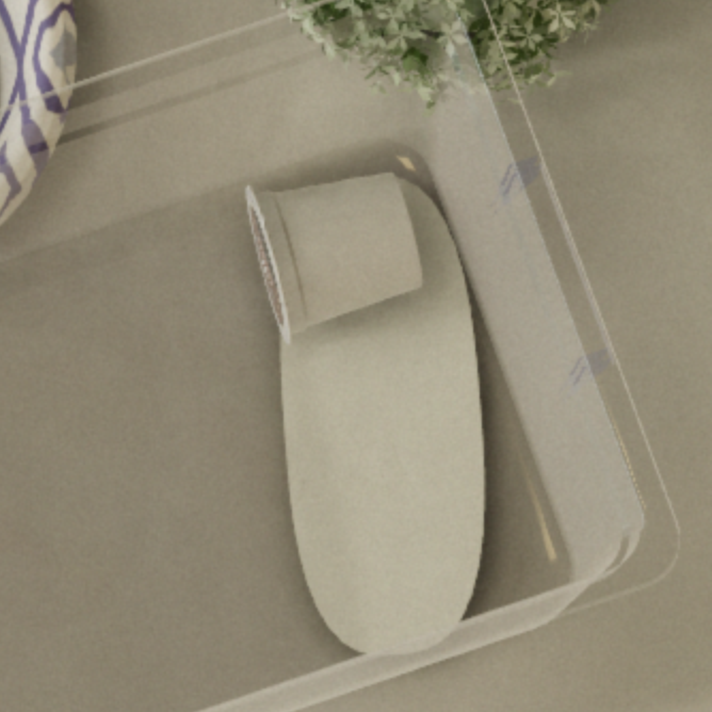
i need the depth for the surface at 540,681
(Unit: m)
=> approx. 1.48 m
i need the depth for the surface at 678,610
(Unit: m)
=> approx. 1.49 m
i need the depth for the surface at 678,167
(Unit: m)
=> approx. 1.52 m
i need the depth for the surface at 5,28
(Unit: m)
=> approx. 1.52 m
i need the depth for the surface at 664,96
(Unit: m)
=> approx. 1.52 m
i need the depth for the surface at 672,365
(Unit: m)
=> approx. 1.50 m
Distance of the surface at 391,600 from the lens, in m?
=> approx. 1.48 m
